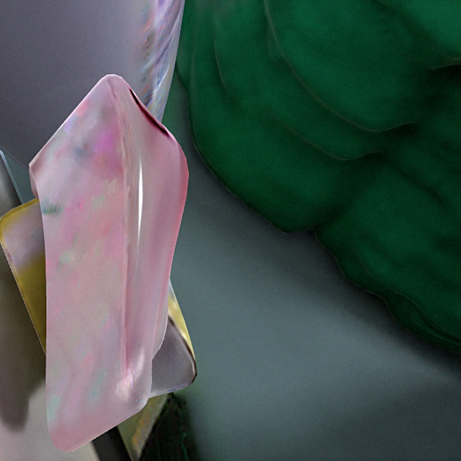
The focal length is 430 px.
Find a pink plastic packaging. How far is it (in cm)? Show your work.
Position in the image: (139, 197)
Opposite edges: (102, 78), (126, 419)
Apparent span = sqrt((126 - 102)^2 + (419 - 78)^2) = 342 px
Actual span: about 8.4 cm
Distance from the camera = focal length * actual span / apparent span = 430 * 8.4 / 342 = 10.6 cm
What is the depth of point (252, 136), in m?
0.238
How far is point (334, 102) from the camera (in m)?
0.182
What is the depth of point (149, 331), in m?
0.109
